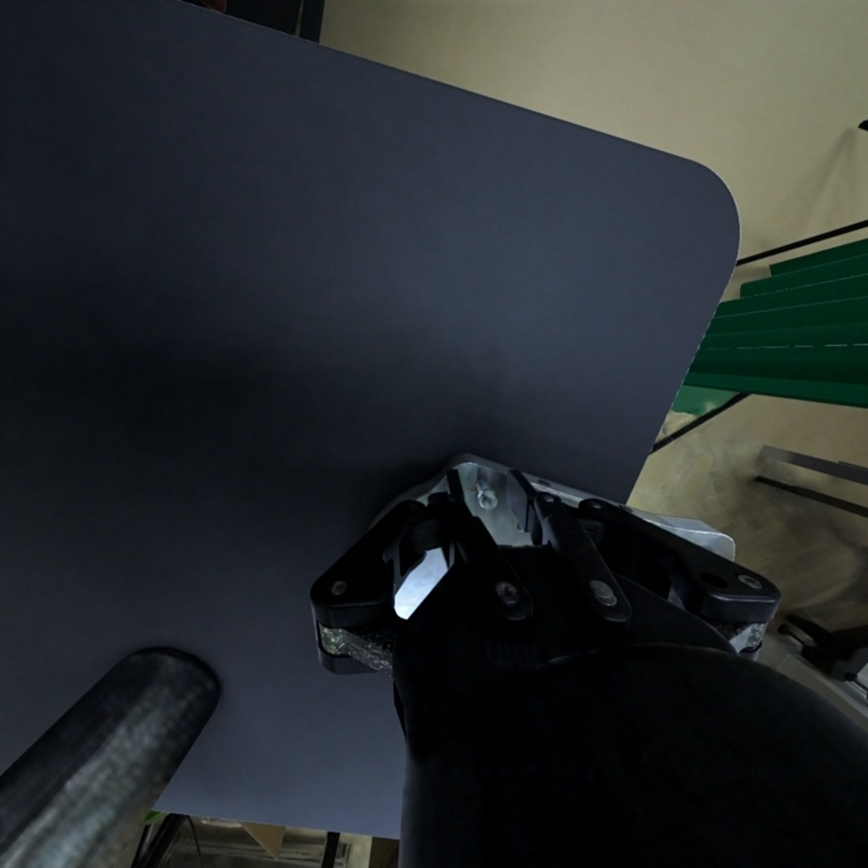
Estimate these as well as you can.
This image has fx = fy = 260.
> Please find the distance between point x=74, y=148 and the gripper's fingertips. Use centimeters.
30.2 cm
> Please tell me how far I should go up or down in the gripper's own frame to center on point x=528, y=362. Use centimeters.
7.6 cm up
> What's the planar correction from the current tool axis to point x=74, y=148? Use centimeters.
23.2 cm to the left / 19.1 cm up
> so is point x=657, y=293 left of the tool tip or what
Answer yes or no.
no
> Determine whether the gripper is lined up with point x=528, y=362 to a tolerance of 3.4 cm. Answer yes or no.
no
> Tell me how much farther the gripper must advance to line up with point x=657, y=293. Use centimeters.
2.7 cm
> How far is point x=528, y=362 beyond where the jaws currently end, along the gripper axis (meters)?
0.027 m
